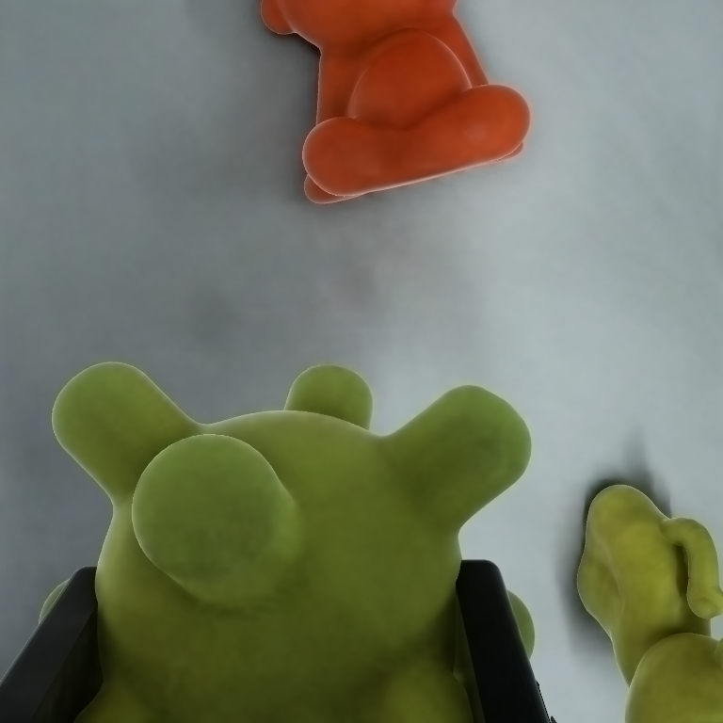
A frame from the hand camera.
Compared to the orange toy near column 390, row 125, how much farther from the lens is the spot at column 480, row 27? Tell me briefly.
Around 3.6cm deeper.
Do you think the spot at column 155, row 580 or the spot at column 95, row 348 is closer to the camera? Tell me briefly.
The spot at column 155, row 580 is closer to the camera.
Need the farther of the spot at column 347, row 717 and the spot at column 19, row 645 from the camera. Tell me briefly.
It's the spot at column 19, row 645.
